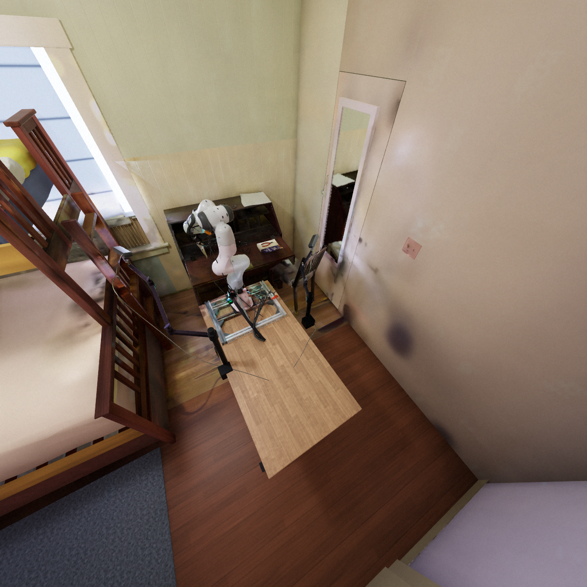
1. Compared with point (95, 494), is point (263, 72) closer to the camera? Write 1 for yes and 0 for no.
0
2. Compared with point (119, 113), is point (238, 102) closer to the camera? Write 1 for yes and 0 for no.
0
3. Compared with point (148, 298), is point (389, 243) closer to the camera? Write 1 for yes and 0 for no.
1
